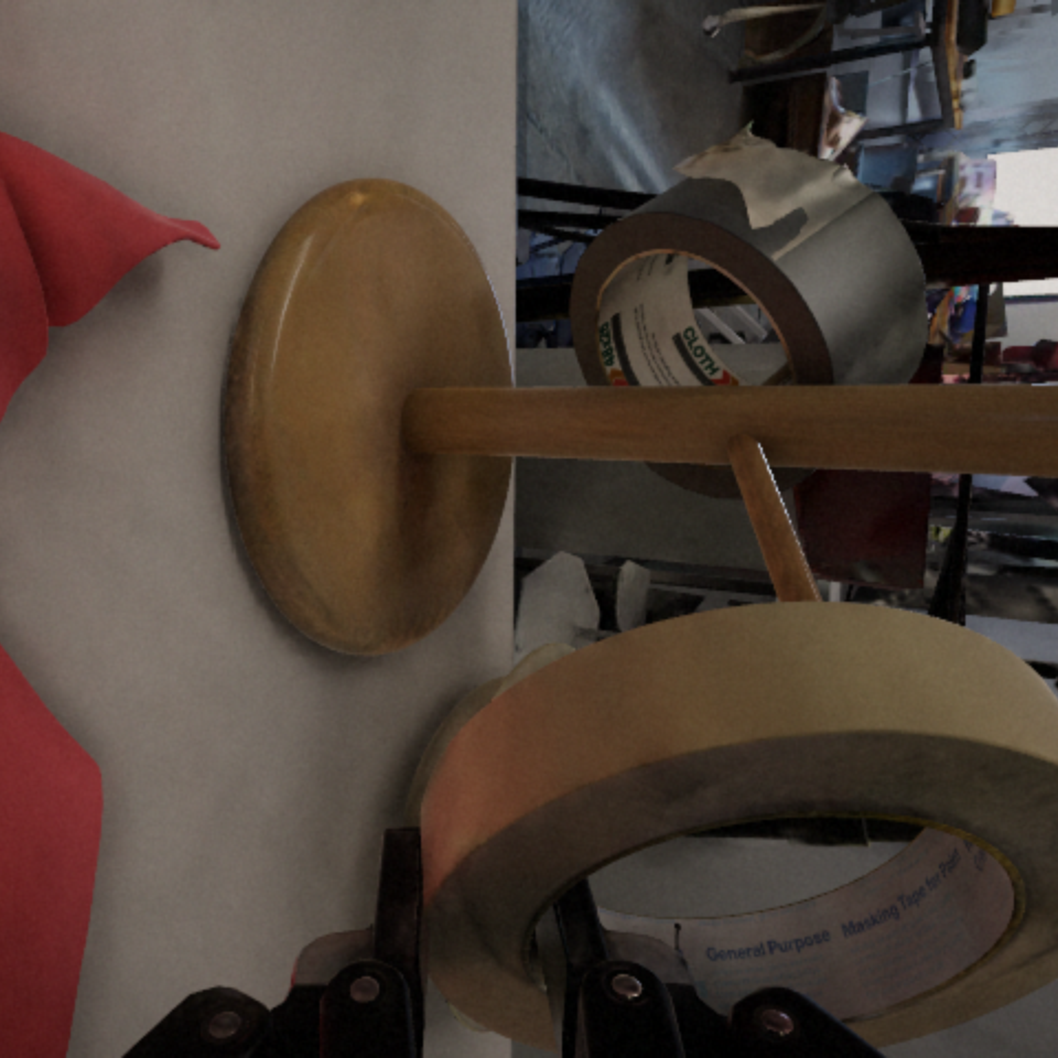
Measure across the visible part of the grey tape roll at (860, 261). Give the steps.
Actual size ≈ 9.7 cm
Edge pixels: (584, 253), (916, 253)
Size in pixels = 916 - 584 = 332 px
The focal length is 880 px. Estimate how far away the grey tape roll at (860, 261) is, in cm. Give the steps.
Depth = focal length · actual size / size in pixels = 880 · 9.7 / 332 = 25.7 cm
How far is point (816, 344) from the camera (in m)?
0.244
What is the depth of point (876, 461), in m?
0.232
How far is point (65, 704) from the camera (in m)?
0.216
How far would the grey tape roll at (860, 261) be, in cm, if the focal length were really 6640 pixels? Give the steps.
Depth = focal length · actual size / size in pixels = 6640 · 9.7 / 332 = 194.0 cm
